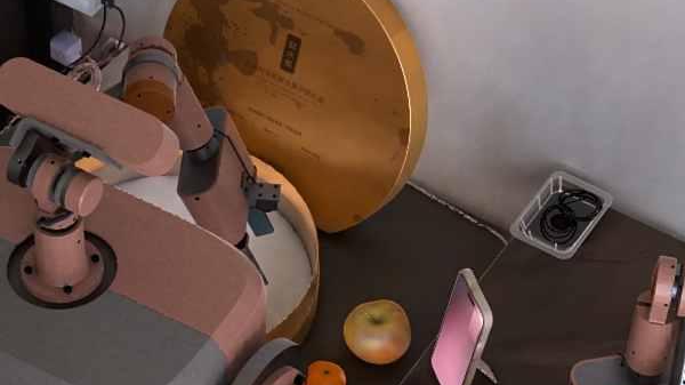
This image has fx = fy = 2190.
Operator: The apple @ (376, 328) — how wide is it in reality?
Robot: Roughly 0.08 metres
